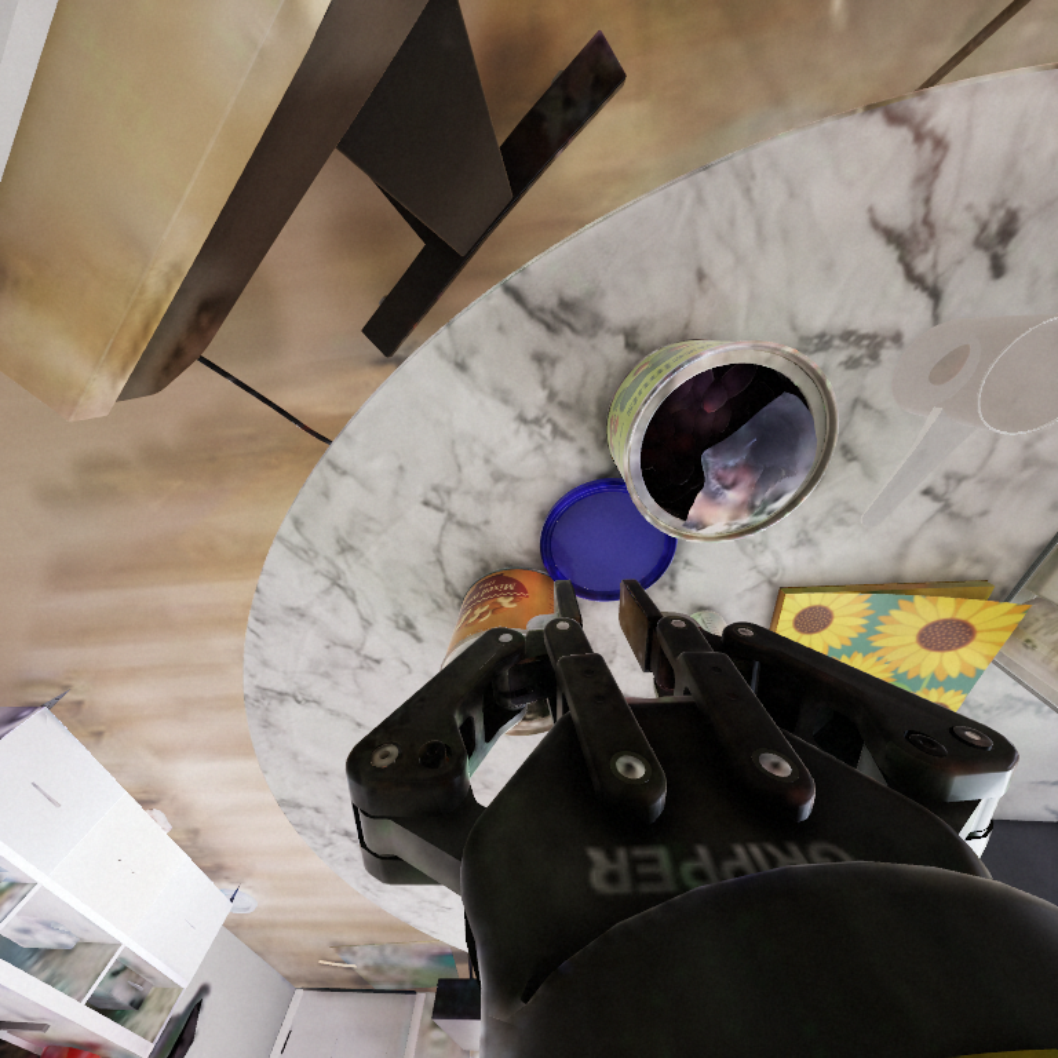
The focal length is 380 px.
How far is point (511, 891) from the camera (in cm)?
5.5
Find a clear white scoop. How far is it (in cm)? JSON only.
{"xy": [1015, 358], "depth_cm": 17.9}
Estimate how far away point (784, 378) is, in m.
0.171
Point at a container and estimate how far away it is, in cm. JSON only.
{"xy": [703, 436], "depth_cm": 18.4}
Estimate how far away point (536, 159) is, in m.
0.654
